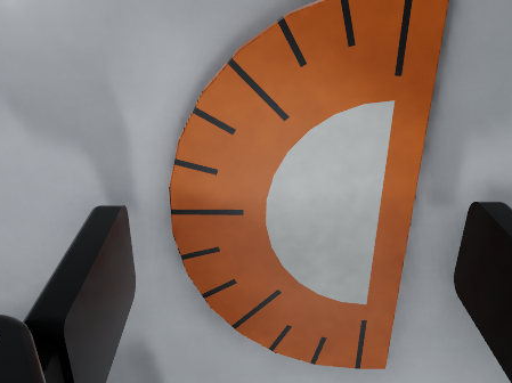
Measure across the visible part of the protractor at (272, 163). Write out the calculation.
Physical span ~ 5.4 cm
Endpoints: (176, 147), (415, 188)
Span in the image = sqrt((415 - 176)**2 + (188 - 147)**2) = 242 px
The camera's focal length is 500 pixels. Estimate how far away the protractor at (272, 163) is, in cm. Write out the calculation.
Distance from the camera = focal length * physical span / span in the image = 500 * 5.4 / 242 = 11.2 cm
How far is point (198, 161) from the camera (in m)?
0.108
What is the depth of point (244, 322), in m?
0.127
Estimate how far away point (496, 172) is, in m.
0.114
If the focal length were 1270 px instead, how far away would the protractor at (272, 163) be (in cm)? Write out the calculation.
Distance from the camera = focal length * physical span / span in the image = 1270 * 5.4 / 242 = 28.3 cm
